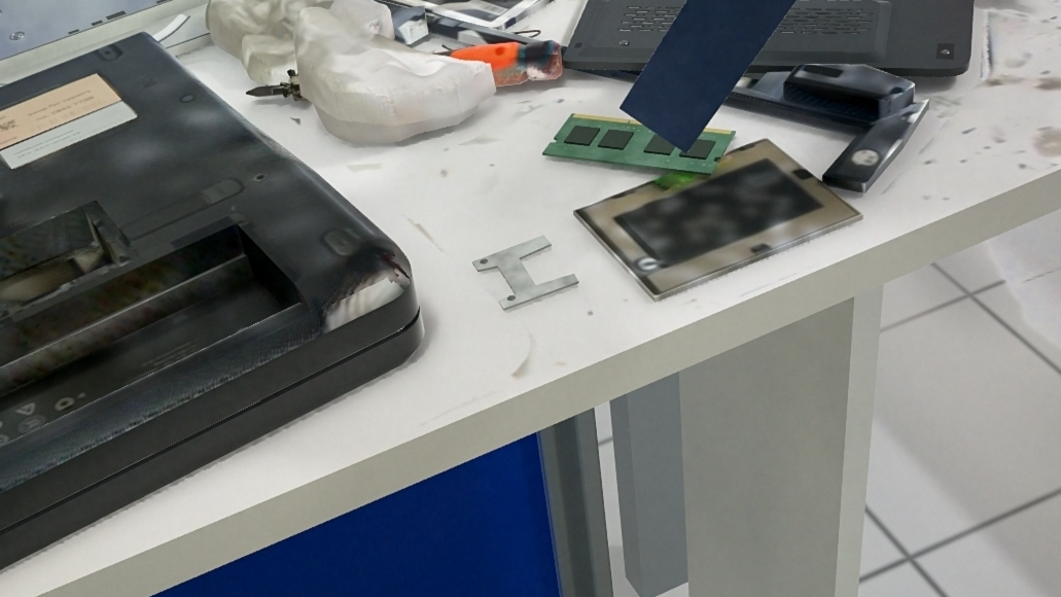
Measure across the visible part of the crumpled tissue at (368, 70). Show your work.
Actual span ≈ 6.1 cm
Edge pixels: (298, 79), (458, 59)
Span in the image = √((458 − 298)² + (79 − 59)²) = 161 px
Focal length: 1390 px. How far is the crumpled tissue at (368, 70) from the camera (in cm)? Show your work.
Distance from the camera = focal length × actual span / span in the image = 1390 × 6.1 / 161 = 52.7 cm
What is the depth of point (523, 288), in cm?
45.9
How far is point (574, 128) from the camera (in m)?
0.524
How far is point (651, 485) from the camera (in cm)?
125.0
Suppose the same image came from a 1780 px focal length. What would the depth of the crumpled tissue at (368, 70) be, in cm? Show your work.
Distance from the camera = focal length × actual span / span in the image = 1780 × 6.1 / 161 = 67.4 cm
